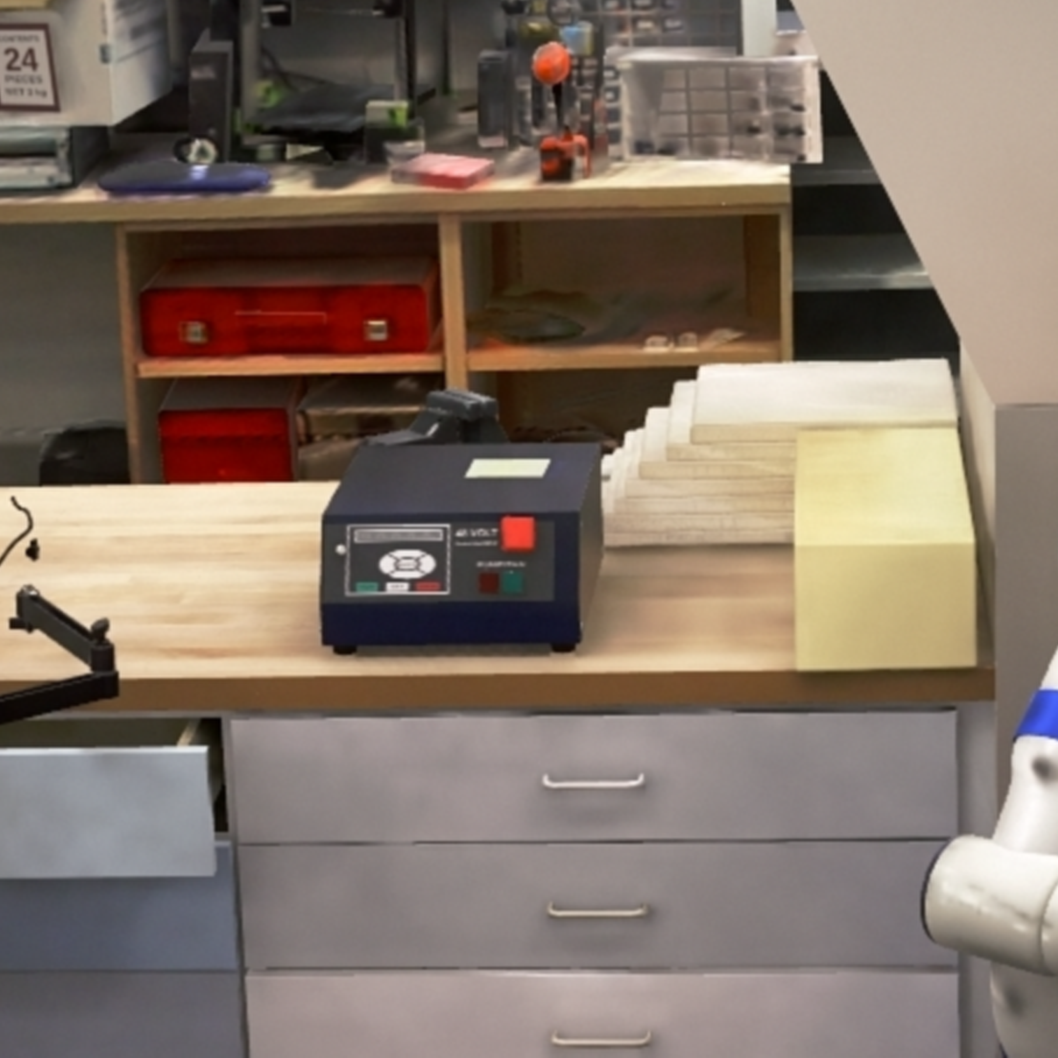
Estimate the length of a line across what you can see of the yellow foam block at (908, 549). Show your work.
Real size ≈ 18.4 cm
Edge pixels: (795, 549), (976, 549)
Size in pixels = 976 - 795 = 181 px
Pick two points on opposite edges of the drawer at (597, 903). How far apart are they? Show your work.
Real size ≈ 14.1 cm
Edge pixels: (597, 841), (597, 967)
Size in pixels = 967 - 841 = 126 px
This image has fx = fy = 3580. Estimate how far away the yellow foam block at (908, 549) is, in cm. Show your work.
Depth = focal length * real size / size in pixels = 3580 * 18.4 / 181 = 363.9 cm
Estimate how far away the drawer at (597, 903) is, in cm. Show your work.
Depth = focal length * real size / size in pixels = 3580 * 14.1 / 126 = 400.6 cm
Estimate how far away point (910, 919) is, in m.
3.779
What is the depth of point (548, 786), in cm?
374.7
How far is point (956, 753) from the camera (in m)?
3.727
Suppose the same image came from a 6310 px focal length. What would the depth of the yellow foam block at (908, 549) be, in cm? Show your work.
Depth = focal length * real size / size in pixels = 6310 * 18.4 / 181 = 641.5 cm
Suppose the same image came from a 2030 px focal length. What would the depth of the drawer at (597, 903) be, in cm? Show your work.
Depth = focal length * real size / size in pixels = 2030 * 14.1 / 126 = 227.2 cm
